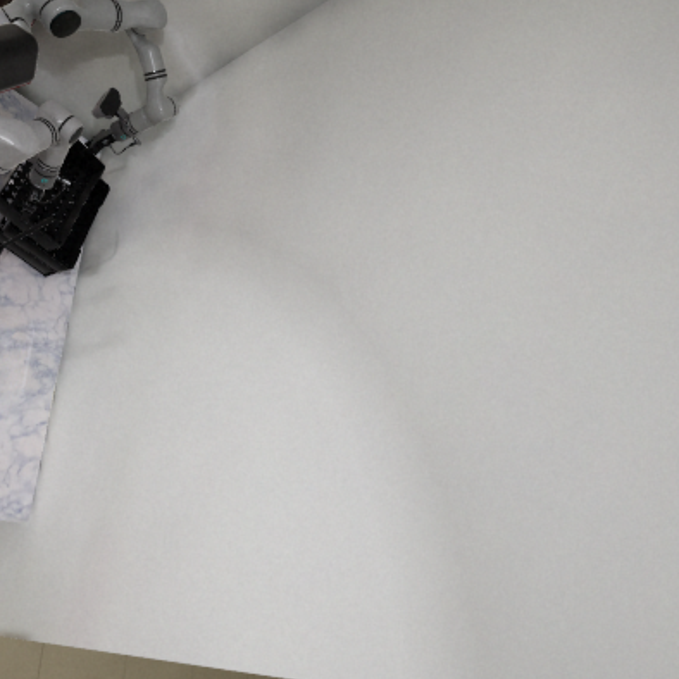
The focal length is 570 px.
Depth to pixel x=474, y=357, please.
Answer:
Roughly 94.4 centimetres from the viewpoint.
I need the actual distance from pixel x=474, y=357 to pixel x=426, y=147, not the on-screen one.
Answer:
Straight line: 45.1 centimetres.
What's the camera depth reading for pixel x=278, y=400?
Answer:
112.1 centimetres or so.
In the actual world, pixel x=554, y=183 is how far from pixel x=216, y=635?
Answer:
Approximately 96.9 centimetres.
How far is pixel x=524, y=114 located from pixel x=278, y=400?
Answer:
Straight line: 68.7 centimetres.
what depth is pixel x=554, y=183 at
Answer:
It's about 97.5 centimetres away.
